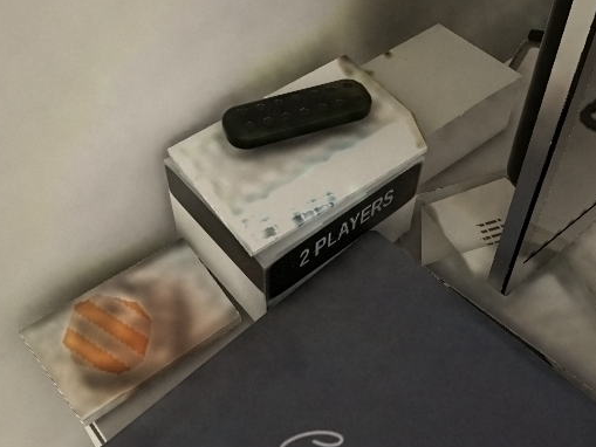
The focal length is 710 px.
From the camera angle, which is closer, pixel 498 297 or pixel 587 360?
pixel 587 360

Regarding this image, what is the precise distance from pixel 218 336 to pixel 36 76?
22.1 cm

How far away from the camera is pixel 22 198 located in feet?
1.512

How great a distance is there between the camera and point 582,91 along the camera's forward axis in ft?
1.204

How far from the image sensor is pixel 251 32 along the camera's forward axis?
518mm

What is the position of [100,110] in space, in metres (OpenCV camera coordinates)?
(-0.130, -0.074, 0.462)

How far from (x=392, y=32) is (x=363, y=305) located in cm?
28.8

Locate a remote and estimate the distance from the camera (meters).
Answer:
[349, 94], 0.532 meters

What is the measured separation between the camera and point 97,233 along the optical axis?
533 millimetres

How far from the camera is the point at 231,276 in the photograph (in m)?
0.520

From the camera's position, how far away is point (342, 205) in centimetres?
48.7

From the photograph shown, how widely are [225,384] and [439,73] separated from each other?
0.332 meters

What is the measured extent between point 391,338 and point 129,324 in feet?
0.627

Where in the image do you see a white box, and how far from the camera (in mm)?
(399, 207), 541 mm

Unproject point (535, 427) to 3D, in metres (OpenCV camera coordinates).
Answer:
(0.145, 0.125, 0.434)

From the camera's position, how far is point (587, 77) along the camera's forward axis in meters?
0.360

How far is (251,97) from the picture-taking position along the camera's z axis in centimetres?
56.4

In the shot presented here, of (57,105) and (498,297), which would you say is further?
(498,297)

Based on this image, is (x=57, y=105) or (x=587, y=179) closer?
(x=57, y=105)
